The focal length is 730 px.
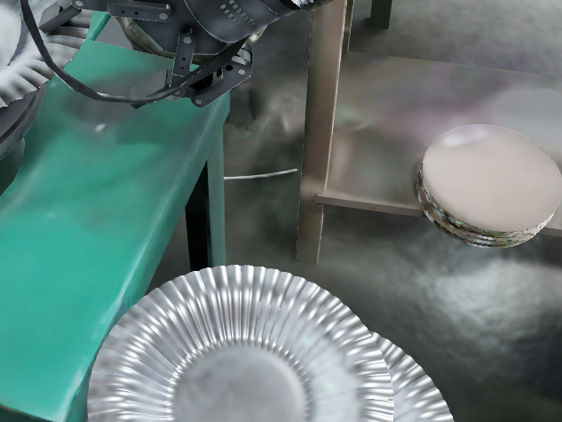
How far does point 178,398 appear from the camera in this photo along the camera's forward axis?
53.9 cm

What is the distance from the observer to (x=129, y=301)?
0.587 metres

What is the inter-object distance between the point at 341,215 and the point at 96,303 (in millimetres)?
1024

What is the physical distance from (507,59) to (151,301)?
1.512 m

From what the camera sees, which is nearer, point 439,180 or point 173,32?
point 173,32

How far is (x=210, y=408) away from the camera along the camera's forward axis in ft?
1.756

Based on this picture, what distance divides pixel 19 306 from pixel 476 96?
3.596 ft

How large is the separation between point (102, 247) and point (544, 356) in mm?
1024

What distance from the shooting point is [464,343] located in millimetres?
1373

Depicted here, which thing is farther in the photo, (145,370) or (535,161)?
(535,161)

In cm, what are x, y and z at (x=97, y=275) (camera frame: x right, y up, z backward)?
(-14.4, -5.1, -57.4)

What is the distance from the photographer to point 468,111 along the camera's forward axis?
1410mm

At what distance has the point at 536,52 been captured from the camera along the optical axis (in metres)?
1.863

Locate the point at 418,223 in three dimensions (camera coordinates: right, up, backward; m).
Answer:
(0.288, -0.026, -1.537)

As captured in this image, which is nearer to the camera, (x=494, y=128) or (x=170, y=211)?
(x=170, y=211)

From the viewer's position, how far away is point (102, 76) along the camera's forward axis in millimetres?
707

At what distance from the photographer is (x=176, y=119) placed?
2.224ft

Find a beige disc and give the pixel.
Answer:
(503, 169)
